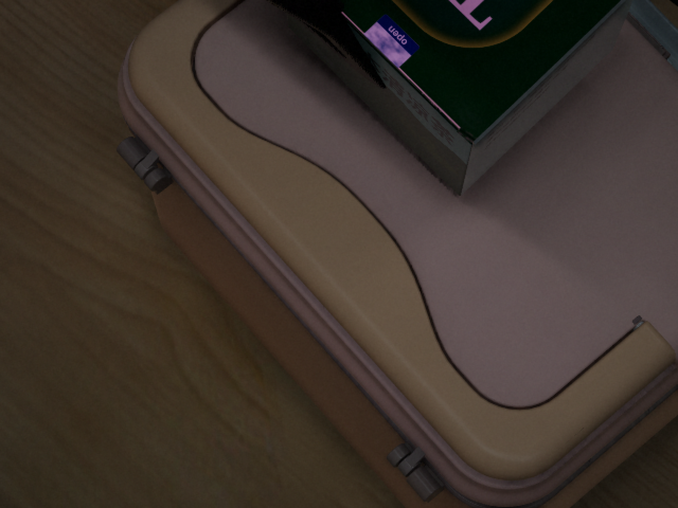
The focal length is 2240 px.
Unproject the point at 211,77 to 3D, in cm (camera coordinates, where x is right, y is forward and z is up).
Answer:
(-4.4, 76.5, 6.0)

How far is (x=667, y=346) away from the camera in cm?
73.6

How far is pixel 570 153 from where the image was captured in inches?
29.88

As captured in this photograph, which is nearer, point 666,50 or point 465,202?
point 465,202

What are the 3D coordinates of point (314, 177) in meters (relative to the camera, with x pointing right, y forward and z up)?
(-0.008, 0.752, 0.026)

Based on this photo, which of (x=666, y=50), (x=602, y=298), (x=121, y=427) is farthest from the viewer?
(x=121, y=427)

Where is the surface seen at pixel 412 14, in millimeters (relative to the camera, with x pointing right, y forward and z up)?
(22, 680, 73)

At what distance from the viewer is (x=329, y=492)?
876 mm

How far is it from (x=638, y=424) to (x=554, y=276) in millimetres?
76

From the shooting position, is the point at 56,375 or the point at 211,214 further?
the point at 56,375

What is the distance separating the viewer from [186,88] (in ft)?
2.501

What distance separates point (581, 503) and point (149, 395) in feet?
0.573

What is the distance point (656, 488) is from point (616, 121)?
18.0 cm

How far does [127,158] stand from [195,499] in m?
0.160

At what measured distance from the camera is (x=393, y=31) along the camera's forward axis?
679 millimetres

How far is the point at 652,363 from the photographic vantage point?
73.4 cm

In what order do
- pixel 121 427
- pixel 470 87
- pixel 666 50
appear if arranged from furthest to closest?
pixel 121 427 > pixel 666 50 > pixel 470 87

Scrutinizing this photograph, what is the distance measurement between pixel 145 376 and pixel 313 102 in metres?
0.176

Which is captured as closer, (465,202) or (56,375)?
(465,202)

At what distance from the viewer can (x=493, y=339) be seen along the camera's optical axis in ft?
2.415

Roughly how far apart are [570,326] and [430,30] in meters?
0.119

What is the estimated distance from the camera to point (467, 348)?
735mm

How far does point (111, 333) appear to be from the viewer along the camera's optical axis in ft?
2.941
